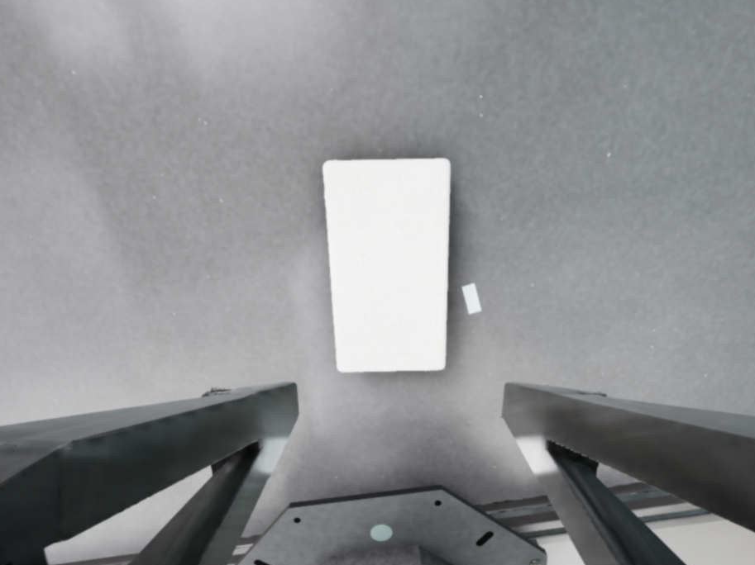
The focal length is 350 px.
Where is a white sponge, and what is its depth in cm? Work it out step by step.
Pixel: (388, 334)
Opposite edges: (386, 159), (390, 370)
Span in the image = sqrt((390 - 386)^2 + (370 - 159)^2) = 211 px
Actual span: about 10.4 cm
Depth = focal length * actual span / span in the image = 350 * 10.4 / 211 = 17.3 cm
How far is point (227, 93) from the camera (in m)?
0.176
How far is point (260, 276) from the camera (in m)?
0.202
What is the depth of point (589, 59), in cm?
17.4
